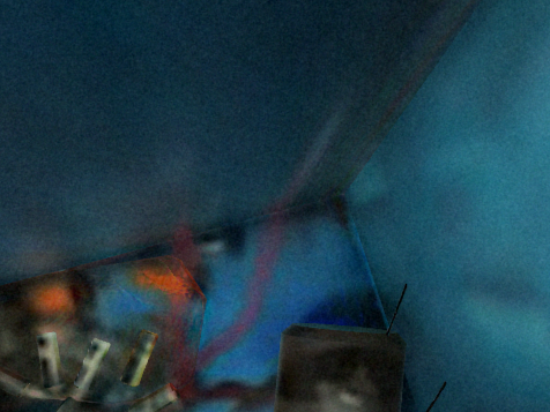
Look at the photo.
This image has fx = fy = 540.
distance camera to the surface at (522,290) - 68 millimetres.
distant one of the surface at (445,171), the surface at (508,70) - The surface at (445,171).
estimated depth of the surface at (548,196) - 58 millimetres.
